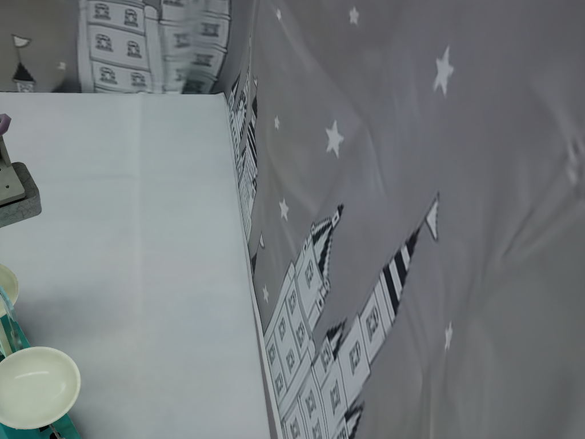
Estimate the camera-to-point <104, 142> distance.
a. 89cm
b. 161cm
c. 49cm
a.
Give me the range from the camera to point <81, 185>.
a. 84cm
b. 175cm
a.
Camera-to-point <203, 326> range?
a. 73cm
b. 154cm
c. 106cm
a.
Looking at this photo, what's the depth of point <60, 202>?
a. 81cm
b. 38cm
a.
